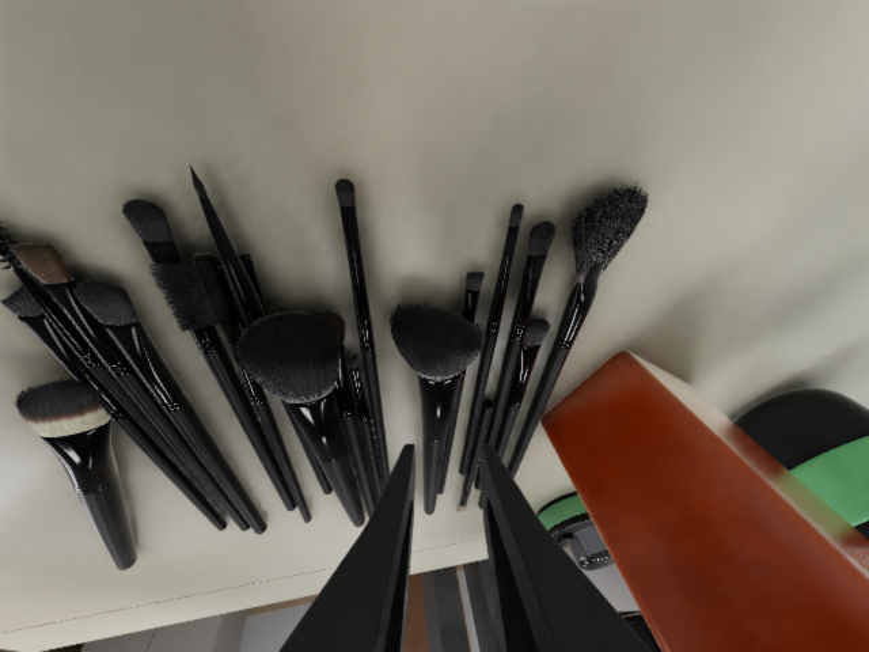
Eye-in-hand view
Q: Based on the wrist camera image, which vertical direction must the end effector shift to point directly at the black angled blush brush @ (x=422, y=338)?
up

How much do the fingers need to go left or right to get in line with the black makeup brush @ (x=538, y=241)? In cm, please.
3 cm to the right

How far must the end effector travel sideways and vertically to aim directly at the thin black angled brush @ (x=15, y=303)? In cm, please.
13 cm to the left, 5 cm up

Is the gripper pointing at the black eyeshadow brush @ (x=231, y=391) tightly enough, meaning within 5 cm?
no

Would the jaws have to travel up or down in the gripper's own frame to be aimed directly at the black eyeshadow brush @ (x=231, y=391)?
up

